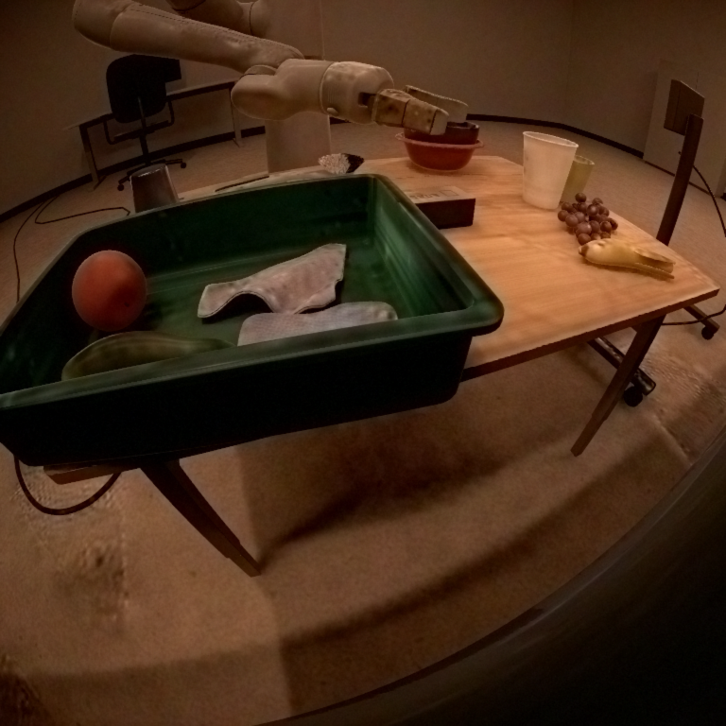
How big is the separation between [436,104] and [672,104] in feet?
2.34

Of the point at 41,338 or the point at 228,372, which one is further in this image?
the point at 41,338

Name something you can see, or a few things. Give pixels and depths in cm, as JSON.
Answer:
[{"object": "red fruit", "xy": [106, 277], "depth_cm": 24.9}, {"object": "white cup", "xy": [554, 152], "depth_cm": 42.8}, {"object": "yellow banana", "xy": [599, 254], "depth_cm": 35.7}, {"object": "grey cloth", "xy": [285, 289], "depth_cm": 30.2}, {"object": "dark red grapes", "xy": [588, 220], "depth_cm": 44.3}]

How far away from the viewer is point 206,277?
0.35 metres

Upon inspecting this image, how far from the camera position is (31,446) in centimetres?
16.7

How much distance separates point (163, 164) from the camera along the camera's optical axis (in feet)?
1.23

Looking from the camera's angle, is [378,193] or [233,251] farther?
[233,251]

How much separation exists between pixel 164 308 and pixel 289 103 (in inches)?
12.71

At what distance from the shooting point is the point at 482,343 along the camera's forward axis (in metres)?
0.28

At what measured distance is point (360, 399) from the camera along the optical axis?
0.20 meters

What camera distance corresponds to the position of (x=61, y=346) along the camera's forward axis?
0.843 ft

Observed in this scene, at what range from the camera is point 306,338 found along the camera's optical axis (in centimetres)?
16.1

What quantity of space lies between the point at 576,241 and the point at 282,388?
431 millimetres

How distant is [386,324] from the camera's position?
166 mm

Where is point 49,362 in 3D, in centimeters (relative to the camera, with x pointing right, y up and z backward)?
(-25.8, 0.0, -23.6)

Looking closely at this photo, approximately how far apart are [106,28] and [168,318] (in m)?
0.51

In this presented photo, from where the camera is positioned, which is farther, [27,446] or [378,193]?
[378,193]

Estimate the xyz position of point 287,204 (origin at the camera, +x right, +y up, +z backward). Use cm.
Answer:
(-7.4, 15.6, -34.5)
